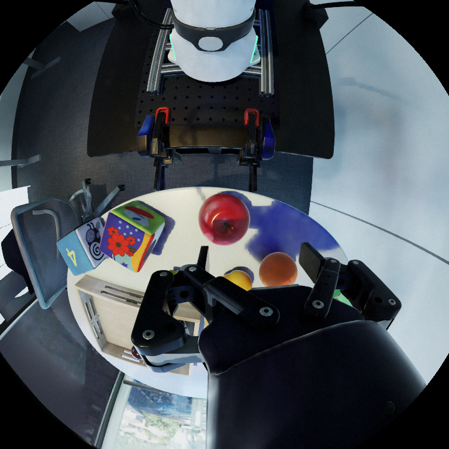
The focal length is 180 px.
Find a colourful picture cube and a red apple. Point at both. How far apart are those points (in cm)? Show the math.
Colourful picture cube: pixel (141, 237), depth ≈ 22.6 cm
Red apple: pixel (230, 211), depth ≈ 23.2 cm
Gap in the image plane ≈ 12.7 cm
Depth gap = 23.2 - 22.6 = 0.6 cm
Distance = sqrt(gap in the image plane^2 + depth gap^2) = sqrt(12.7^2 + 0.6^2) = 12.7 cm
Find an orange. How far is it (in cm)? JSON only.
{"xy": [285, 271], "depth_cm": 26.8}
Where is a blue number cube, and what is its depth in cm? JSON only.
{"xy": [86, 241], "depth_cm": 23.9}
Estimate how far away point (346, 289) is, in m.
0.107
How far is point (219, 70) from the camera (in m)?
0.232
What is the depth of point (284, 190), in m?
1.354
